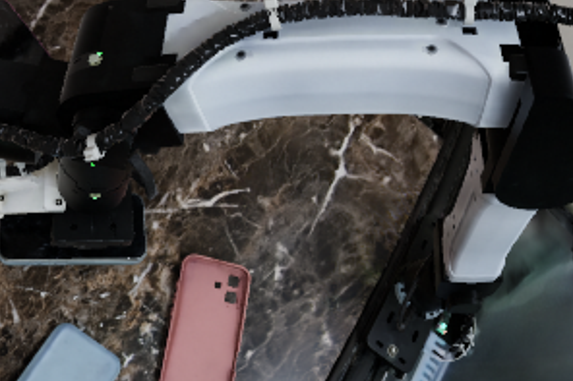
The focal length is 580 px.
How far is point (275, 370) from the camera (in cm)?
58.5
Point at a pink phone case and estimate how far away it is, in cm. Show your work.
Position in the image: (188, 345)
Opposite edges: (168, 325), (241, 338)
Size in pixels = √((241 − 168)² + (338 − 325)²) = 74 px
True size ≈ 7.5 cm
Depth = focal length × true size / size in pixels = 580 × 7.5 / 74 = 58.8 cm
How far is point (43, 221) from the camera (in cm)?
54.3
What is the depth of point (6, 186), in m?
0.44
